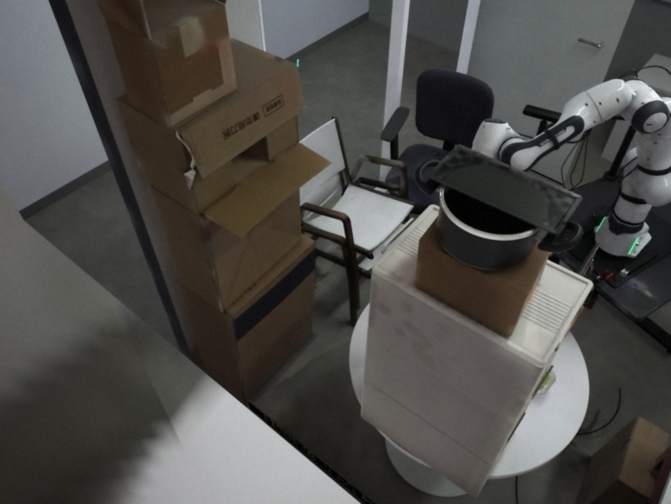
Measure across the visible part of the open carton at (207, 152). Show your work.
True span ≈ 62.9 cm
Edges: (148, 184), (304, 102)
Apparent span = √((304 - 148)² + (184 - 102)²) = 176 px
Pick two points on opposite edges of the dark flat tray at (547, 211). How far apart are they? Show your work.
True span ≈ 30.1 cm
Edges: (443, 159), (570, 216)
Apparent span = √((570 - 443)² + (216 - 159)²) = 139 px
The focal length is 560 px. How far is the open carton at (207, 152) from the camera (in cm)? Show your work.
Depth = focal length × true span / apparent span = 560 × 62.9 / 176 = 200.1 cm
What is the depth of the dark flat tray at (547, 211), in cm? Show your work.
Depth = focal length × true span / apparent span = 560 × 30.1 / 139 = 121.3 cm
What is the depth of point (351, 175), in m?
3.174
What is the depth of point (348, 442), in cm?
272.6
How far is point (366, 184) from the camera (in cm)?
313.9
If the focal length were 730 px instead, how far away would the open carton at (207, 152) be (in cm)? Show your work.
Depth = focal length × true span / apparent span = 730 × 62.9 / 176 = 260.9 cm
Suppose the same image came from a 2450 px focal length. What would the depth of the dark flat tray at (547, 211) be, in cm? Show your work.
Depth = focal length × true span / apparent span = 2450 × 30.1 / 139 = 530.5 cm
